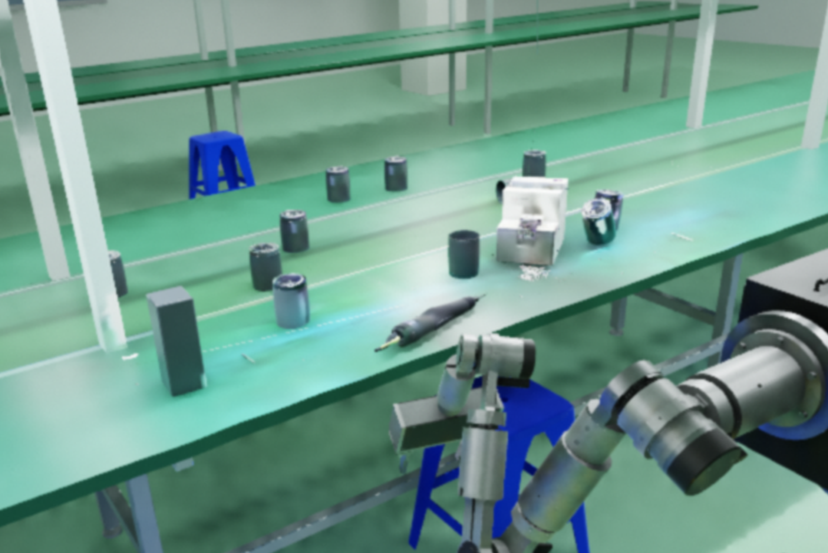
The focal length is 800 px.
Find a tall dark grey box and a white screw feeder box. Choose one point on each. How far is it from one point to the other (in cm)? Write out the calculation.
Tall dark grey box: at (178, 345), depth ≈ 132.9 cm
White screw feeder box: at (543, 208), depth ≈ 181.5 cm
Offset across the image ≈ 76.8 cm
Depth offset = 181.5 - 132.9 = 48.6 cm
Total distance = sqrt(offset across the image^2 + depth offset^2) = sqrt(76.8^2 + 48.6^2) = 90.9 cm
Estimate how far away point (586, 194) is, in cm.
231.5
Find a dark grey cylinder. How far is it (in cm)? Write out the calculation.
Location: (261, 265)
Edge pixels: (264, 243), (267, 291)
Apparent size = sqrt((267 - 264)^2 + (291 - 243)^2) = 48 px
Actual size ≈ 11.0 cm
Depth = focal length * actual size / apparent size = 800 * 11.0 / 48 = 183.3 cm
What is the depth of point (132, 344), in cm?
155.5
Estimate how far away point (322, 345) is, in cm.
151.2
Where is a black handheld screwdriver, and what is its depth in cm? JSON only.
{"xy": [454, 309], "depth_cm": 156.2}
